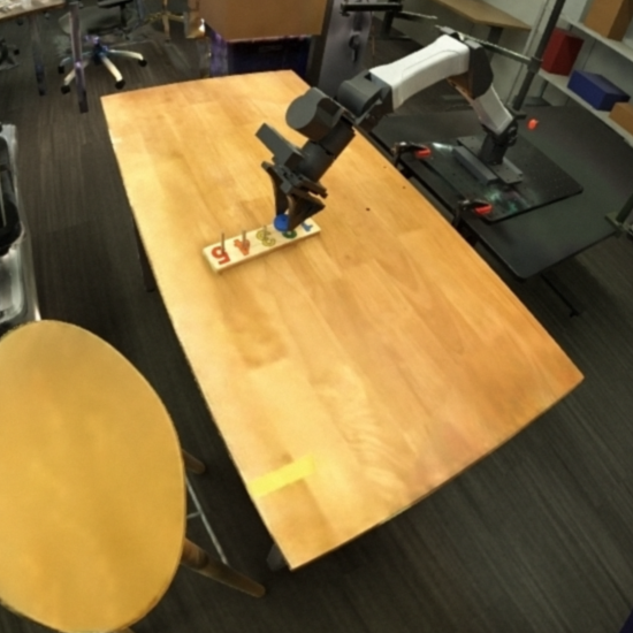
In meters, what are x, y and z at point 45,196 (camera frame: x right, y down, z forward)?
(-1.316, -0.545, 1.870)

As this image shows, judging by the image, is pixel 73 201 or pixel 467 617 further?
pixel 73 201

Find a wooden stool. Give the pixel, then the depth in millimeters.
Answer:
[83,479], 487 millimeters

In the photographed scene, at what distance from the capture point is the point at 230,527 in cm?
120.7

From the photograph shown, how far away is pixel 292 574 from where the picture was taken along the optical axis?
114.9 cm

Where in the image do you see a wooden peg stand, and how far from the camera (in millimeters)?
(258, 242), 787 millimeters

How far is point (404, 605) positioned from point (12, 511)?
1.095 meters

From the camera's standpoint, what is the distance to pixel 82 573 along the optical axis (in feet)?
1.333

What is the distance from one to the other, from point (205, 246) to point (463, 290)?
18.65 inches

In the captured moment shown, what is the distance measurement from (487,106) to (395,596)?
1298 millimetres

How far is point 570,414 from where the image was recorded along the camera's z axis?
1.582 m

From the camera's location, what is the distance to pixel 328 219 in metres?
0.869

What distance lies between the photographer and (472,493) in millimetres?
1360

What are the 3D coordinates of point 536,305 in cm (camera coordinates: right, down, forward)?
(100.7, -3.5, 191.5)

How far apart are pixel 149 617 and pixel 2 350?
35.86 inches

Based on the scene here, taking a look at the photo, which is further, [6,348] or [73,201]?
[73,201]

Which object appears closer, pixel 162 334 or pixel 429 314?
pixel 429 314

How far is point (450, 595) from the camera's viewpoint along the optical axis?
3.770ft

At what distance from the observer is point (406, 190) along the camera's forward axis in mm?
968
